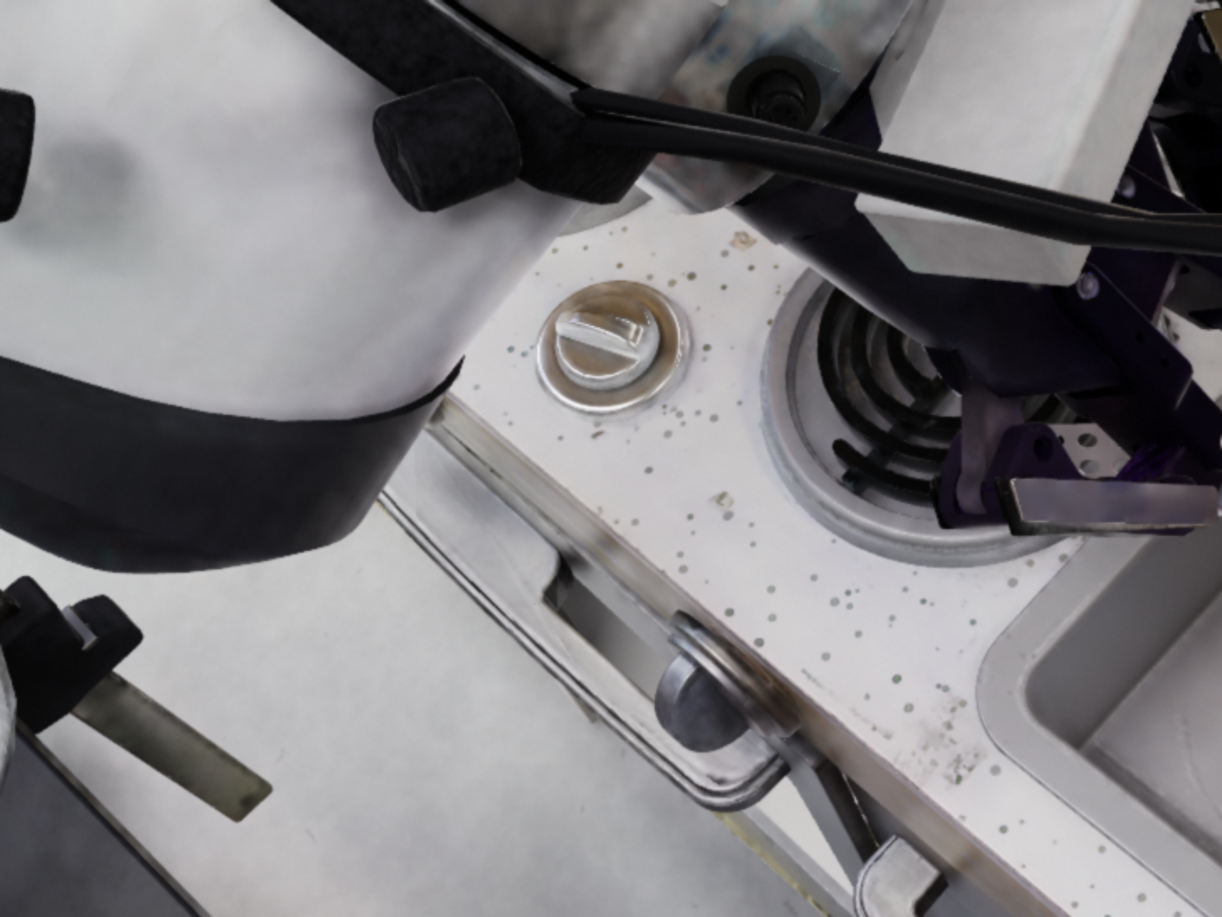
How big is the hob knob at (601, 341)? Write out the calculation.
Actual size ≈ 3.5 cm
Endpoints: (556, 341), (657, 341)
Size in pixels = 657 - 556 = 101 px
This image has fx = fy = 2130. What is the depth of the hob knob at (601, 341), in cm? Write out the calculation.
Distance from the camera = focal length × actual size / size in pixels = 2130 × 3.5 / 101 = 73.8 cm
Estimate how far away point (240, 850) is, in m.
1.300
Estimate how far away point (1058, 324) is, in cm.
46.7
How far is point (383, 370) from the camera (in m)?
0.316
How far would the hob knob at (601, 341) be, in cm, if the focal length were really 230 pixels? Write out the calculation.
Distance from the camera = focal length × actual size / size in pixels = 230 × 3.5 / 101 = 8.0 cm
